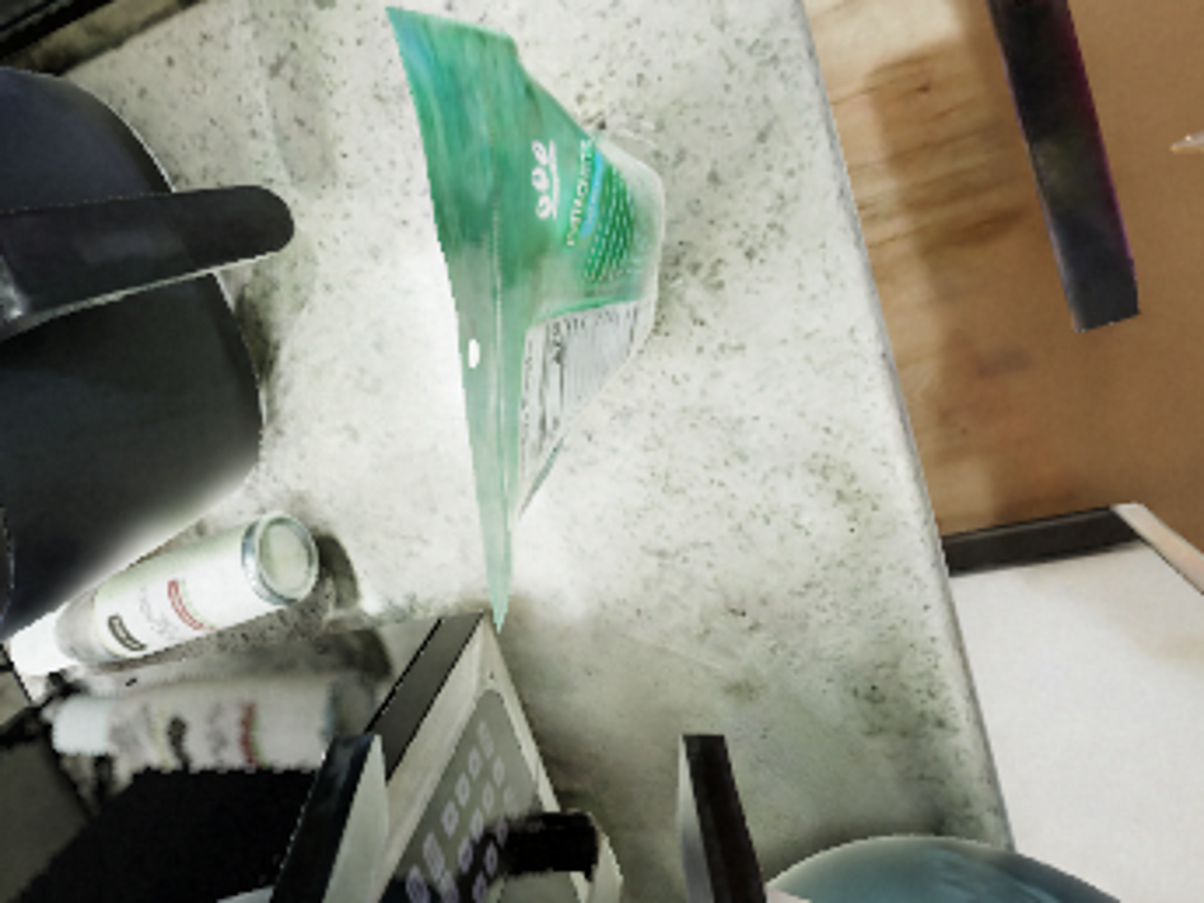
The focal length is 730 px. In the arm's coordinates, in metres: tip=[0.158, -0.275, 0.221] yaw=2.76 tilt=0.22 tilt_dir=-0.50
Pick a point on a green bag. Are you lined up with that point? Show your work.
Green bag: at (540, 194)
Where the gripper would land: (662, 378)
Offset right in the picture ≈ -0.024 m
Offset up in the picture ≈ 0.093 m
Picture right, in the arm's axes = (cos(yaw), sin(yaw)) = (cos(2.76), sin(2.76)) = (-0.928, 0.372)
Picture up, in the arm's axes = (-sin(yaw), cos(yaw)) = (-0.372, -0.928)
Move = offset right × picture right + offset up × picture up = -0.024 × (-0.928, 0.372) + 0.093 × (-0.372, -0.928) = (-0.012, -0.095) m
Target = tip + move = (0.158, -0.275) + (-0.012, -0.095) = (0.146, -0.370) m
Distance to move = √((-0.012)² + (-0.095)²) = 0.096 m
Lined up (within 0.02 m)? 0.096 ≥ 0.02, so no
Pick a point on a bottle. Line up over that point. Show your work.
Bottle: at (257, 572)
Where the gripper would land: (662, 378)
Offset right in the picture ≈ -0.203 m
Offset up in the picture ≈ -0.105 m
Picture right, in the arm's axes = (cos(yaw), sin(yaw)) = (cos(2.76), sin(2.76)) = (-0.928, 0.372)
Picture up, in the arm's axes = (-sin(yaw), cos(yaw)) = (-0.372, -0.928)
Move = offset right × picture right + offset up × picture up = -0.203 × (-0.928, 0.372) + (-0.105) × (-0.372, -0.928) = (0.227, 0.022) m
Target = tip + move = (0.158, -0.275) + (0.227, 0.022) = (0.385, -0.253) m
Distance to move = √(0.227² + 0.022²) = 0.228 m
Lined up to begin with (within 0.02 m)? 0.228 ≥ 0.02, so no
